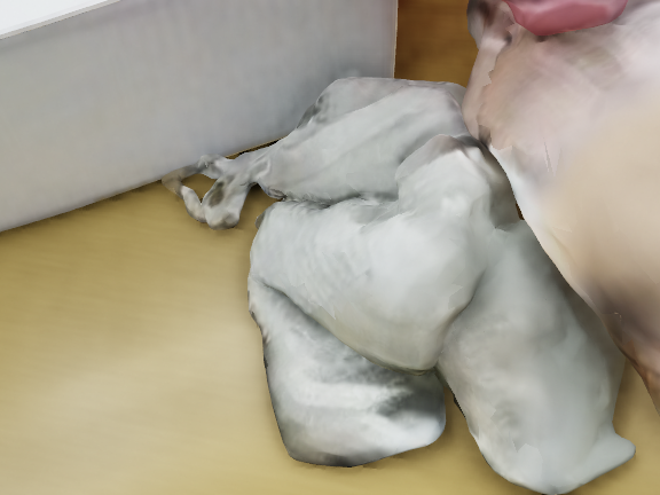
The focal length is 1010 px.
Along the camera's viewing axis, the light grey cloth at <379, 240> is 31.4 centimetres out.
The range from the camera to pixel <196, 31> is 36.3 centimetres.
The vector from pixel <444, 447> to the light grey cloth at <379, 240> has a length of 7.2 centimetres.
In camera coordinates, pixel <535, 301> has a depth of 31.8 centimetres.
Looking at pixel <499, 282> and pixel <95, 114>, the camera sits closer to pixel <499, 282>.
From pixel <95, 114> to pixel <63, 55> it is 3.1 centimetres.
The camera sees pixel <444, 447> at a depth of 33.0 centimetres.
